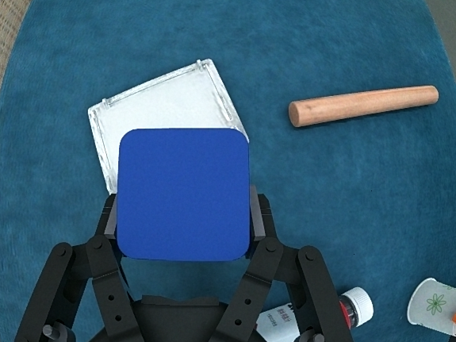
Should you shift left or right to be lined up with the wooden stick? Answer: right
